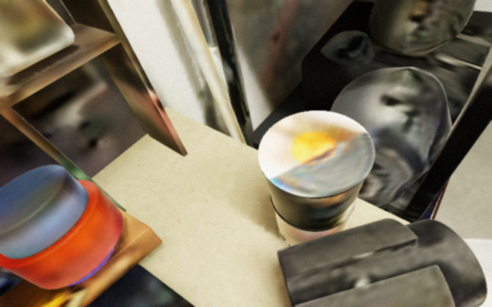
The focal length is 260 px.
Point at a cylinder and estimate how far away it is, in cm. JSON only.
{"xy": [301, 176], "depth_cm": 20.4}
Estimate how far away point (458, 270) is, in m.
0.193
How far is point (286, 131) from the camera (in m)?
0.240
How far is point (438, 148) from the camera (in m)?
0.514
